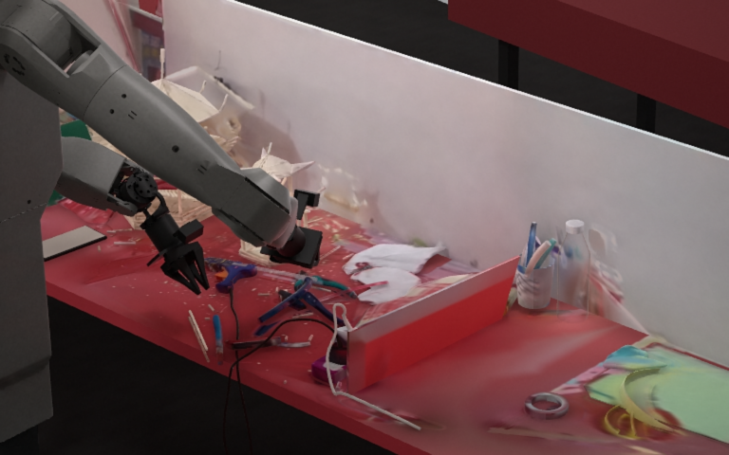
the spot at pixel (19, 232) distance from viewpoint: 374 cm
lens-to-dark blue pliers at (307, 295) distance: 421 cm
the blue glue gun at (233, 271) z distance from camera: 431 cm
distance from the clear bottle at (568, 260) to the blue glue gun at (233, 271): 67 cm
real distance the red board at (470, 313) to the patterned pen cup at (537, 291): 17 cm
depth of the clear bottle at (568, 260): 407 cm
